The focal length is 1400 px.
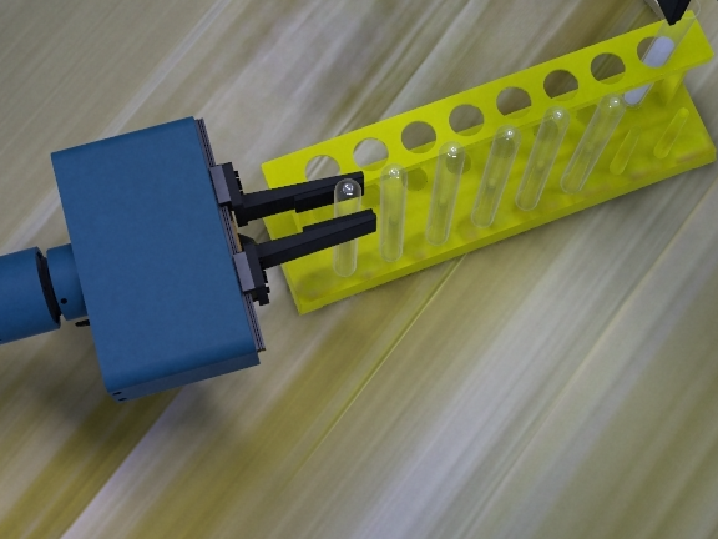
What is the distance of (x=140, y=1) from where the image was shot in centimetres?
98.3

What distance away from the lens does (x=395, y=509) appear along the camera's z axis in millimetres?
881

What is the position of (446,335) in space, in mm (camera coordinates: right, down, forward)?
(57, 43, 914)

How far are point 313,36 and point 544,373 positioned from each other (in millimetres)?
284

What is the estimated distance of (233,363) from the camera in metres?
0.766

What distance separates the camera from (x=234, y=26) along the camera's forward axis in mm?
977

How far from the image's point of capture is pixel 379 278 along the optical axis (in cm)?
91.2

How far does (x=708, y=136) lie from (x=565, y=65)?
5.12 inches

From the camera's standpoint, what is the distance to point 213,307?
2.473 feet

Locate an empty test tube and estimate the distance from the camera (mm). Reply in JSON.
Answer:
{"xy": [350, 187], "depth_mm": 763}

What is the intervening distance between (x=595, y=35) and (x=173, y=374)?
0.411 meters

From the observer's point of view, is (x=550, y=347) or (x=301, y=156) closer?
(x=301, y=156)

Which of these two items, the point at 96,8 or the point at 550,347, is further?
the point at 96,8

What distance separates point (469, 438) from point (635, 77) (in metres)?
0.250

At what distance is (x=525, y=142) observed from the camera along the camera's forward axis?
93.6 centimetres

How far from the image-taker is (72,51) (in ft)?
3.187

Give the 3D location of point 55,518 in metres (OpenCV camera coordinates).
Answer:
(-0.191, 0.157, 0.878)
